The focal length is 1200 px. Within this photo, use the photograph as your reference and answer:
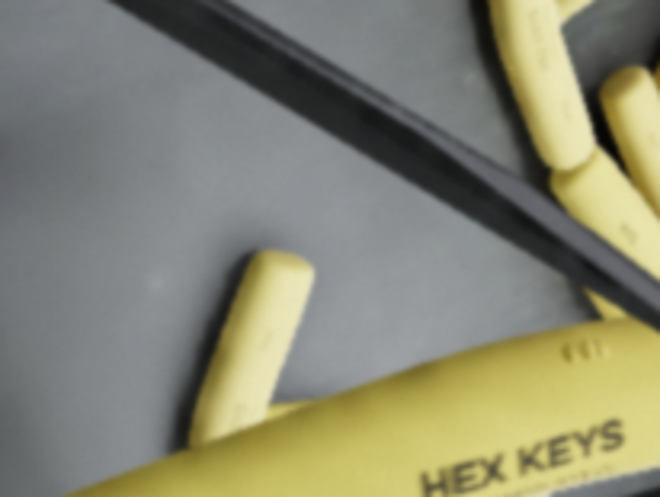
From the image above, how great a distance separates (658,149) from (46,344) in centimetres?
15.5

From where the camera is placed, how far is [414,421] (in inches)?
4.55

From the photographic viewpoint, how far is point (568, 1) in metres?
0.269

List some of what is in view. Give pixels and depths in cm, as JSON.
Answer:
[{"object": "medium yellow hex key", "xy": [597, 184], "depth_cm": 29.0}]

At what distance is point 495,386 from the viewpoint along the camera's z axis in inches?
4.58

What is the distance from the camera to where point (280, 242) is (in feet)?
0.869

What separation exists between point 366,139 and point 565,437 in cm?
8.0

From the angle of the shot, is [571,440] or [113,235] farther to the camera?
[113,235]

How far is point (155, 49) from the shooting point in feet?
0.754

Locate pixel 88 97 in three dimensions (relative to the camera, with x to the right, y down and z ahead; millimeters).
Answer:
(-44, -28, 227)

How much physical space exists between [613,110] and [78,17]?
0.137 metres

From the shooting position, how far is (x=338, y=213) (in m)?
0.270

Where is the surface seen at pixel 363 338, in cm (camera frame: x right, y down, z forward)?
(0.8, 2.2, 29.1)

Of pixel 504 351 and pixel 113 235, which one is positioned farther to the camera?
pixel 113 235

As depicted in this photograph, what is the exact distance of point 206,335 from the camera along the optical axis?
265mm

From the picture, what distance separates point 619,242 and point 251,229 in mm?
96

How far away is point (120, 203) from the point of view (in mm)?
240
